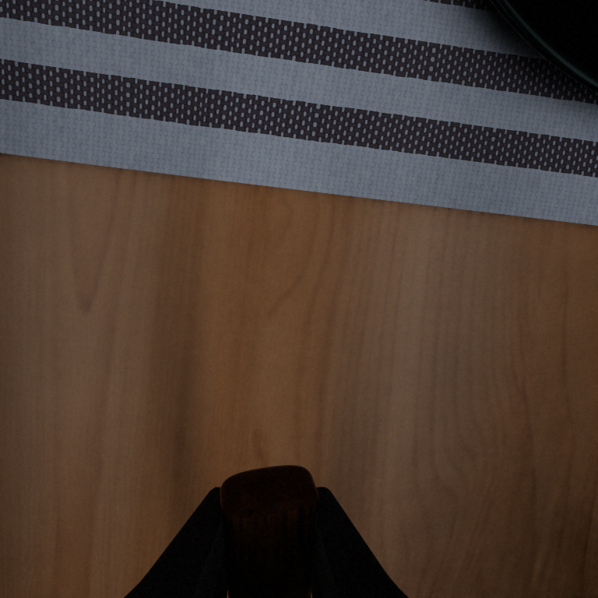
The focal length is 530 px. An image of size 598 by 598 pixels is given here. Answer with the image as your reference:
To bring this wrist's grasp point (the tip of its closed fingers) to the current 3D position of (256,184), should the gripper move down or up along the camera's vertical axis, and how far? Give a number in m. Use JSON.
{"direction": "up", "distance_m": 0.079}

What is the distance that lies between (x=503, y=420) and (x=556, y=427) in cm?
2.1

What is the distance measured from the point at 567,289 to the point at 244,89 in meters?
0.13

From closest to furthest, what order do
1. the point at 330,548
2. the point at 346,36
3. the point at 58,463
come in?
the point at 330,548 → the point at 346,36 → the point at 58,463

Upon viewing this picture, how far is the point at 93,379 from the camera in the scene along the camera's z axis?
18.5 centimetres

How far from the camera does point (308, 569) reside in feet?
0.32

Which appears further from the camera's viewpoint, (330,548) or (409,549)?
(409,549)

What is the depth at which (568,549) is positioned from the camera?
8.47 inches

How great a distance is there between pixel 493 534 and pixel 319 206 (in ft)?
0.48

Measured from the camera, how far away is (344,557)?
0.07 metres

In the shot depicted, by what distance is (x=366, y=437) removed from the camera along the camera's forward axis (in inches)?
7.78

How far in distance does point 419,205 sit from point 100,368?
0.12 meters

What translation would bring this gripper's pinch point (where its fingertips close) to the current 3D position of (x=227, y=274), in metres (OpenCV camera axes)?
(-0.019, -0.050, 0.077)

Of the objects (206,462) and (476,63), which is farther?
(206,462)

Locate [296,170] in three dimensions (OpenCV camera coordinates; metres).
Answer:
(-0.001, -0.042, 0.172)

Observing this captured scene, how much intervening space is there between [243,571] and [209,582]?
0.02m

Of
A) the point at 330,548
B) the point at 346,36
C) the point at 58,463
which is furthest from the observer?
the point at 58,463

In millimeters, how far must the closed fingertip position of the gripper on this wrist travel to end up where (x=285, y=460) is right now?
95

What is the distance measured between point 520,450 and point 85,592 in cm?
17.5

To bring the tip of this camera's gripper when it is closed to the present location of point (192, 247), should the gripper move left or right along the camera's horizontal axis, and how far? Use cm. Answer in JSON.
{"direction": "left", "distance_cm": 3.0}

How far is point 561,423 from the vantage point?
0.665 ft

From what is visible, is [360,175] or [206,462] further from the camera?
[206,462]

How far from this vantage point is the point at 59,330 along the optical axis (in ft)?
0.59

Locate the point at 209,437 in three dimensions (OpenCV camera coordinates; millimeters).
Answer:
(-33, 50, 193)

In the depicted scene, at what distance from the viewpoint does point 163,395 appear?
18.8 centimetres

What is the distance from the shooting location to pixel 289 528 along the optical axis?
0.09 meters

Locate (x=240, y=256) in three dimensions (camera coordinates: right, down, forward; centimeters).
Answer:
(-2.0, -1.4, 18.0)
